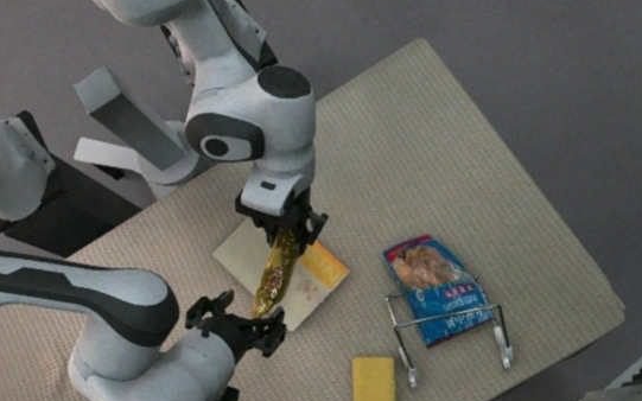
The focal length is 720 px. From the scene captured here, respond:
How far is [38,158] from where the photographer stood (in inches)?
57.04

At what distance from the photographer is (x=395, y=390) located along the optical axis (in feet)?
4.049

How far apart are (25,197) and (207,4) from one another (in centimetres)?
66.4

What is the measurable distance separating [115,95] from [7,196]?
288 mm

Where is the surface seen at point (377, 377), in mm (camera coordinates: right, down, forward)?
(96, 298, 1220)

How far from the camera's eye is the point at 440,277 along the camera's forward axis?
4.069ft

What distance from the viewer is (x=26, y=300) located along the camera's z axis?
0.799 metres

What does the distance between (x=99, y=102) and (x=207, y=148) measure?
578 mm

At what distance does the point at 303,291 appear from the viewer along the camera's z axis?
4.249 feet

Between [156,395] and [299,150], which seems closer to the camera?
[156,395]

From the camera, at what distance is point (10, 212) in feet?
4.607

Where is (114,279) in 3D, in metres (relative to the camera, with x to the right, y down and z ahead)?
(-0.239, 0.091, 0.833)

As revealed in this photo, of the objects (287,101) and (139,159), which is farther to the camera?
(139,159)

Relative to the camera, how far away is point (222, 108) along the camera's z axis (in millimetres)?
953

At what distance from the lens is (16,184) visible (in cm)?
136.2

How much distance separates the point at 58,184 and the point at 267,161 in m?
0.613

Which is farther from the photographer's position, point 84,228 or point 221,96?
point 84,228
